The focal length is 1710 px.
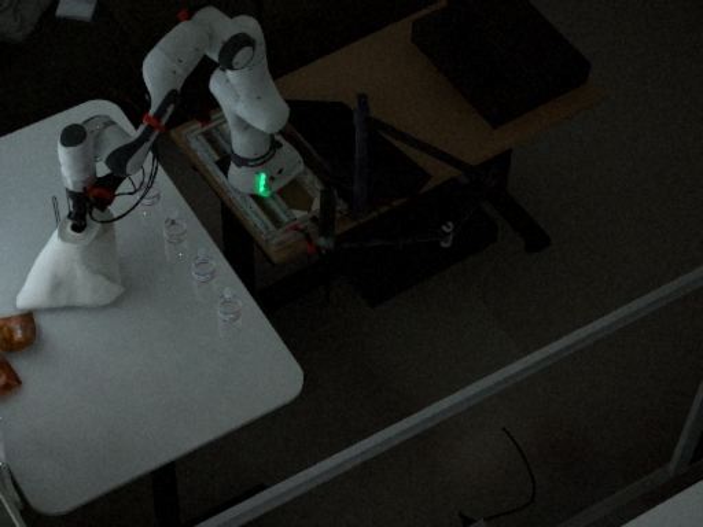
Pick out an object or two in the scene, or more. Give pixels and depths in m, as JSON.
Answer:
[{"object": "water bottle", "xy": [229, 313], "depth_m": 4.514}, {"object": "white paper towel roll", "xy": [73, 271], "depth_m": 4.550}]

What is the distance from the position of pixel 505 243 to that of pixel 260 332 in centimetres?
140.4

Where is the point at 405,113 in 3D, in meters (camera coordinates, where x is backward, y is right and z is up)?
(-5.174, 0.164, 0.454)

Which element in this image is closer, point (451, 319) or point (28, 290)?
point (28, 290)

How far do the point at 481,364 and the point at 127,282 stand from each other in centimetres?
132.2

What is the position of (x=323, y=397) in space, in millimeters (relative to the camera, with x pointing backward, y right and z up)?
(-5405, -89, -423)

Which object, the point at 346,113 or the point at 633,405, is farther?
the point at 633,405

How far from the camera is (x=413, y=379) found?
5.458 metres

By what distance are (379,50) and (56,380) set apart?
1.528m

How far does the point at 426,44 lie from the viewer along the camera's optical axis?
207.50 inches

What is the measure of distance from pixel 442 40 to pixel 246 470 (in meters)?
1.445

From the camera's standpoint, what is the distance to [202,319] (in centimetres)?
466.5

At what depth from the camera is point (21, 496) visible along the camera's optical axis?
5.158m

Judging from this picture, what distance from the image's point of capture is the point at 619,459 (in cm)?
531.6

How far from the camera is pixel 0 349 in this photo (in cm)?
455.8

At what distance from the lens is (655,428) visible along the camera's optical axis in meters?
5.385

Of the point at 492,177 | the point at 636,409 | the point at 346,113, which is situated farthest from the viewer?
the point at 636,409

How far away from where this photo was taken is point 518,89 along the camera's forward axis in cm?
512.1
